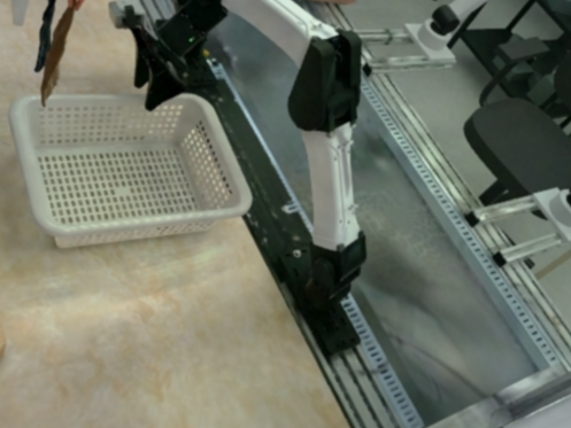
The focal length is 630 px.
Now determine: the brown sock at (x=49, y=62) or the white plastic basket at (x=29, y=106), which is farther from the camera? The white plastic basket.
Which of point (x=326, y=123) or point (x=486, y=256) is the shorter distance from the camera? Point (x=326, y=123).
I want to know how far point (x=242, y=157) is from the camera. About 123.9 cm.
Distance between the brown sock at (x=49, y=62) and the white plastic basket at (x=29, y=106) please About 37.7 cm.
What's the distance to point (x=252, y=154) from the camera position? About 125.4 cm.
